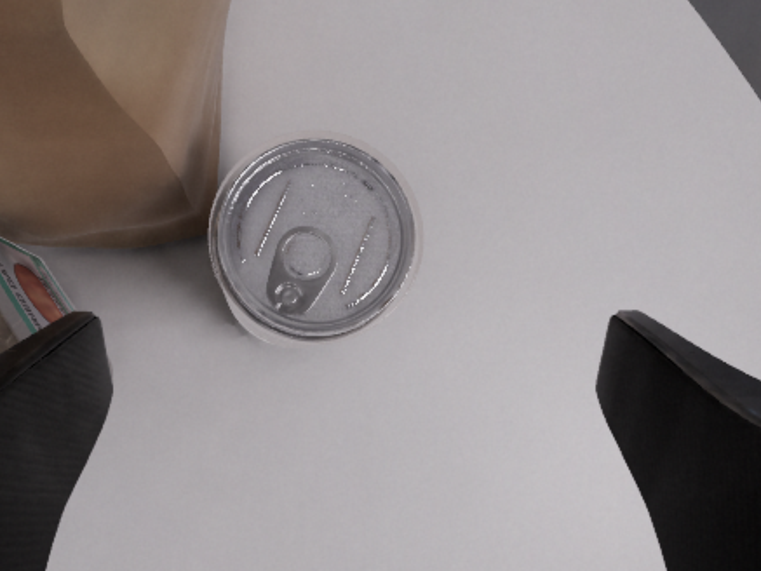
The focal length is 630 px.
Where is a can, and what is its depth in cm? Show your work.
Position in the image: (331, 258)
Edges: (289, 132), (341, 340)
Apparent span = √((341 - 289)² + (340 - 132)²) = 214 px
Actual span ≈ 7.3 cm
Depth = focal length · actual span / apparent span = 630 · 7.3 / 214 = 21.5 cm
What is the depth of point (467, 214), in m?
0.35
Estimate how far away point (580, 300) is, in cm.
34.8
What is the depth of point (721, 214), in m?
0.38
